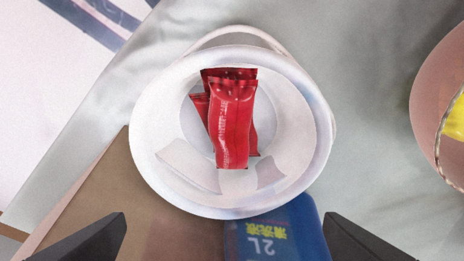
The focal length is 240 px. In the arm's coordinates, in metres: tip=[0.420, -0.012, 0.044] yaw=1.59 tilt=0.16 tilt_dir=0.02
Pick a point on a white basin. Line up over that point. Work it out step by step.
White basin: pixel (200, 171)
Where the gripper would land: (227, 103)
Offset right in the picture ≈ -0.034 m
Offset up in the picture ≈ -0.113 m
Picture right, in the arm's axes = (cos(yaw), sin(yaw)) = (cos(1.59), sin(1.59)) = (-0.019, 1.000)
Picture up, in the arm's axes = (-sin(yaw), cos(yaw)) = (-1.000, -0.019)
Move = offset right * picture right + offset up * picture up = -0.034 * (-0.019, 1.000) + (-0.113) * (-1.000, -0.019) = (0.114, -0.032) m
Goal = tip + move = (0.420, -0.012) + (0.114, -0.032) = (0.534, -0.044) m
Distance to move = sqrt(0.114^2 + (-0.032)^2) = 0.118 m
Lined up before moving (within 0.02 m)? 0.118 >= 0.02, so no
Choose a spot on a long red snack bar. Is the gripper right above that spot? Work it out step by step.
Long red snack bar: pixel (224, 138)
Where the gripper would land: (227, 103)
Offset right in the picture ≈ -0.004 m
Offset up in the picture ≈ -0.047 m
Picture right, in the arm's axes = (cos(yaw), sin(yaw)) = (cos(1.59), sin(1.59)) = (-0.019, 1.000)
Picture up, in the arm's axes = (-sin(yaw), cos(yaw)) = (-1.000, -0.019)
Move = offset right * picture right + offset up * picture up = -0.004 * (-0.019, 1.000) + (-0.047) * (-1.000, -0.019) = (0.047, -0.003) m
Goal = tip + move = (0.420, -0.012) + (0.047, -0.003) = (0.467, -0.015) m
Distance to move = sqrt(0.047^2 + (-0.003)^2) = 0.047 m
Lined up (within 0.02 m)? 0.047 >= 0.02, so no
